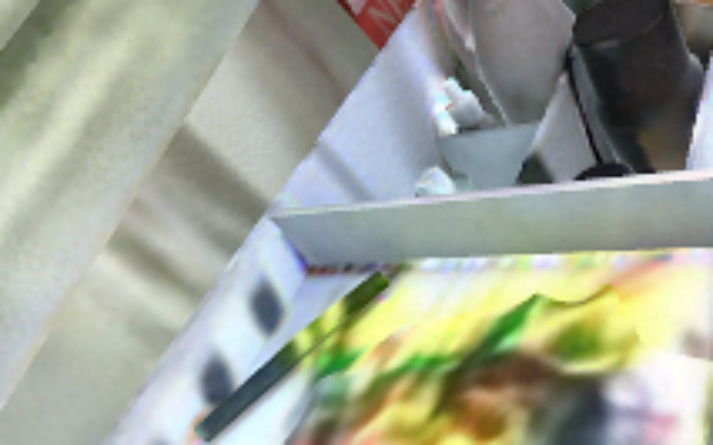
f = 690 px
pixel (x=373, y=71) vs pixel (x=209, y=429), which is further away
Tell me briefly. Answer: The farther one is pixel (x=373, y=71).
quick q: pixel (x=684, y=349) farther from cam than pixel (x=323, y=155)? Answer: No.
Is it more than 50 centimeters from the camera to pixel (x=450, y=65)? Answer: No.
